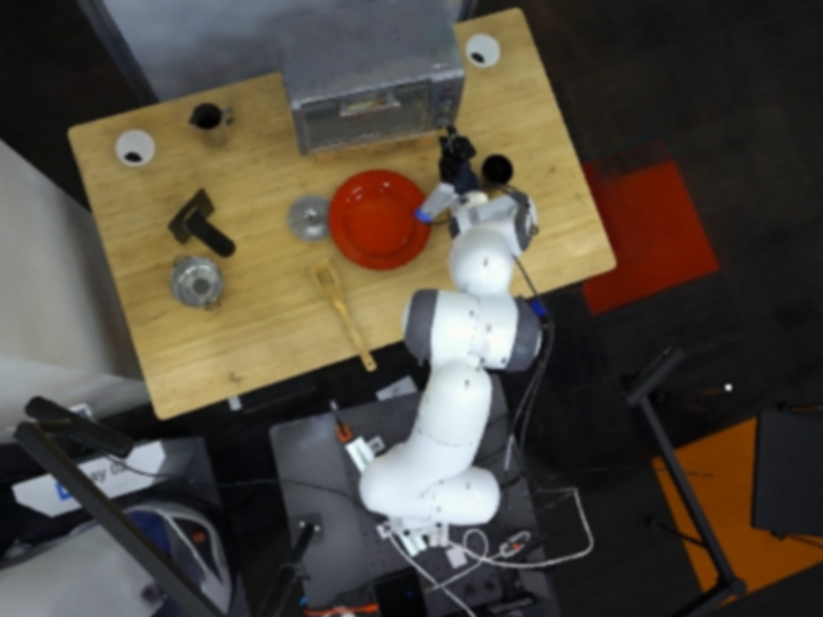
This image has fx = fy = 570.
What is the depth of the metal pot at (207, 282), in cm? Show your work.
Real span ≈ 12.3 cm
Opposite edges: (170, 283), (224, 283)
Span in the image = 224 - 170 = 54 px
Distance from the camera = focal length * real span / span in the image = 570 * 12.3 / 54 = 129.8 cm
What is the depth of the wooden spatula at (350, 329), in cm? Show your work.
Real span ≈ 29.9 cm
Opposite edges: (317, 261), (371, 370)
Span in the image = sqrt((371 - 317)^2 + (370 - 261)^2) = 122 px
Distance from the camera = focal length * real span / span in the image = 570 * 29.9 / 122 = 139.7 cm
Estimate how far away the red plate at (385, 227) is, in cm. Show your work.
Real span ≈ 25.5 cm
Opposite edges: (368, 170), (388, 269)
Span in the image = sqrt((388 - 368)^2 + (269 - 170)^2) = 101 px
Distance from the camera = focal length * real span / span in the image = 570 * 25.5 / 101 = 143.9 cm
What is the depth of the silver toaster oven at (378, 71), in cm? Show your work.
Real span ≈ 38.9 cm
Opposite edges: (283, 90), (459, 55)
Span in the image = sqrt((459 - 283)^2 + (90 - 55)^2) = 179 px
Distance from the camera = focal length * real span / span in the image = 570 * 38.9 / 179 = 123.9 cm
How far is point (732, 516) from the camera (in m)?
2.245
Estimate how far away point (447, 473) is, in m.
0.924
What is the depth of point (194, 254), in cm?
138.3
